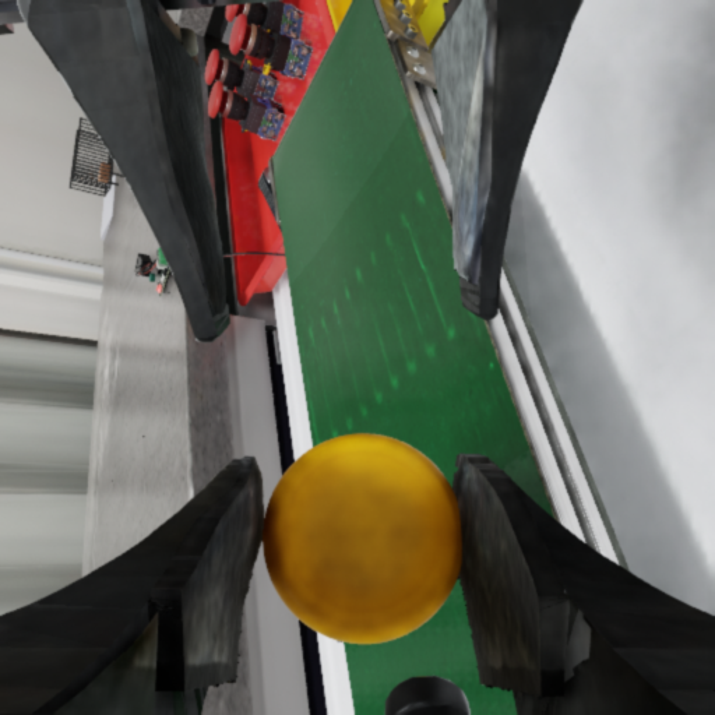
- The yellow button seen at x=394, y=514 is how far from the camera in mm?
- 102 mm.
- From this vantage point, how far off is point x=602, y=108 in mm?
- 266 mm.
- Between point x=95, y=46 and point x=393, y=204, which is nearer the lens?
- Point x=95, y=46.
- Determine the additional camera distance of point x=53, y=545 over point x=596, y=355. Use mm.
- 662 mm.
